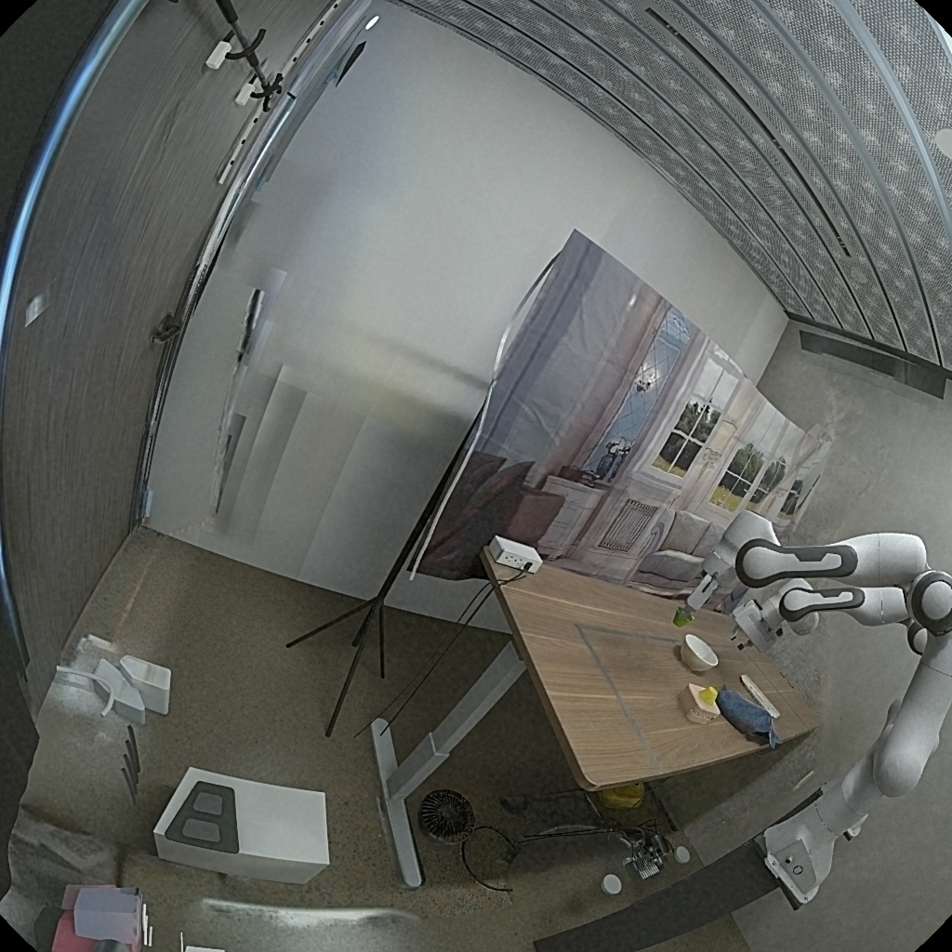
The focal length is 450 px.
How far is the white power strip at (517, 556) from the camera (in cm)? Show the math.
Actual span ≈ 15.9 cm
Edges: (488, 546), (541, 564)
Apparent span = √((541 - 488)² + (564 - 546)²) = 56 px
Depth = focal length × actual span / apparent span = 450 × 15.9 / 56 = 127.8 cm
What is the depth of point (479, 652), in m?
2.181
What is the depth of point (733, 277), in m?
1.846
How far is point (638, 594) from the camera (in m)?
1.524
